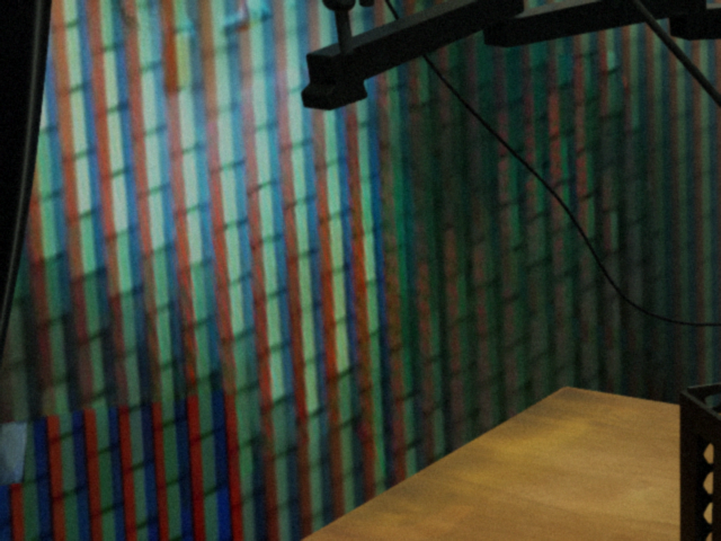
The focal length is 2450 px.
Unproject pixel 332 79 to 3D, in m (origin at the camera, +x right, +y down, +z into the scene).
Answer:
(-0.019, -0.134, 1.718)

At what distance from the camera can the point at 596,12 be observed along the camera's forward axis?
188.2cm

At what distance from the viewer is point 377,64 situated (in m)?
1.74

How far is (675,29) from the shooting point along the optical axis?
1969 millimetres

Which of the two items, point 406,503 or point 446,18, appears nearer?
point 406,503

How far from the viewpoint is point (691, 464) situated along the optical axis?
4.474 ft

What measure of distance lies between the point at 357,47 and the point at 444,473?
1.026 feet

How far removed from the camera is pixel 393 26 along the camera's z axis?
1763mm

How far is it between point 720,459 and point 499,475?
320mm

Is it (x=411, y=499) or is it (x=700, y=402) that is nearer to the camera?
(x=700, y=402)

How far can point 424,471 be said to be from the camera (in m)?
1.64

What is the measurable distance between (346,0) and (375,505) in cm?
35.8

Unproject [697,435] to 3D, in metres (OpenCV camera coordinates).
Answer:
(0.186, 0.091, 1.353)

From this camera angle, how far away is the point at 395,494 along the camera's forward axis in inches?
62.96

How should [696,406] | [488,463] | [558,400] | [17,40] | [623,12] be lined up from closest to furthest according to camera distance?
[696,406]
[17,40]
[488,463]
[558,400]
[623,12]

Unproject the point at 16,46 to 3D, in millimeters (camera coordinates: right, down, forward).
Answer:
(-201, -131, 1434)

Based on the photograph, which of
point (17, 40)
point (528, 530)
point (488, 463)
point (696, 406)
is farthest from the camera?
point (488, 463)

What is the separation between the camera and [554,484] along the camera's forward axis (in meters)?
1.60

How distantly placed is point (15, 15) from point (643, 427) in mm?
547

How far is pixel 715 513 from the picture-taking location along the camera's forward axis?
1337 mm

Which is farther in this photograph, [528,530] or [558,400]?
[558,400]

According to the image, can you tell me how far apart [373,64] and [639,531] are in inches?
16.18

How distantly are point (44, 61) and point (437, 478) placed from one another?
15.16 inches
